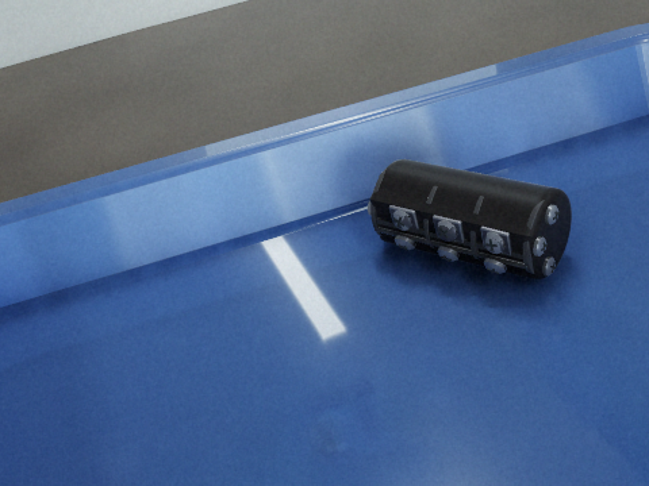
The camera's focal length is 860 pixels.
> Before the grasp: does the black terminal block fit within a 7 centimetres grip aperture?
Yes
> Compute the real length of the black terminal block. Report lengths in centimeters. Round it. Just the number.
6
